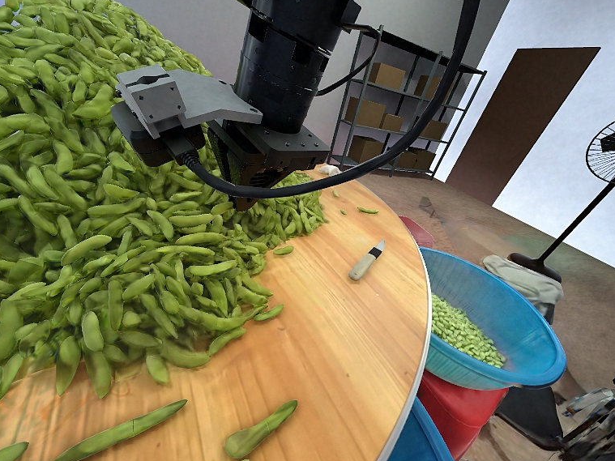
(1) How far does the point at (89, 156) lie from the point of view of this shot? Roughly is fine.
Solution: 11 in.
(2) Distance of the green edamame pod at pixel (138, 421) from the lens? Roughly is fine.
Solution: 7 in.
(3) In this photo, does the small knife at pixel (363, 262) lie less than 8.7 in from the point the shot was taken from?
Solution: No.
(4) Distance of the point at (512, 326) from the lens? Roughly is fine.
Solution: 25 in.
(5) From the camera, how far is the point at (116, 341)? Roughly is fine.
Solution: 8 in.
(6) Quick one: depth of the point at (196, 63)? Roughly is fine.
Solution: 19 in.
